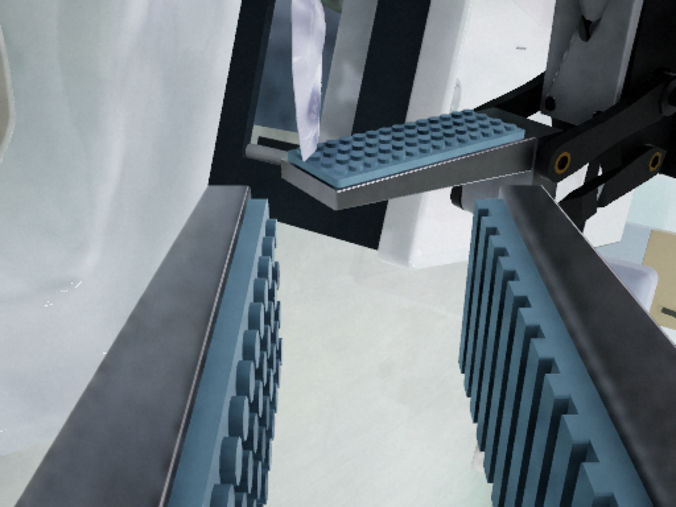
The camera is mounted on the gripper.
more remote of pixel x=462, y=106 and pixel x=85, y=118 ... pixel x=462, y=106
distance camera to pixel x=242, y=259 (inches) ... 2.6
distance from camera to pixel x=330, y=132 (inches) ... 33.0
